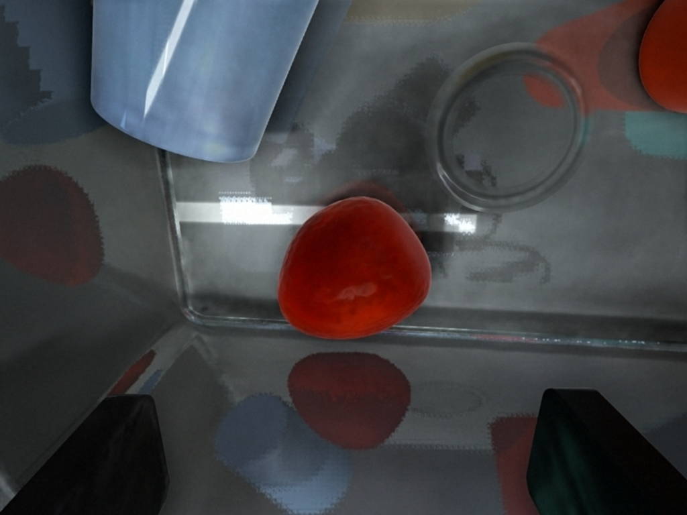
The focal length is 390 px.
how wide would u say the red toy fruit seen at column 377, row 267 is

about 43 mm

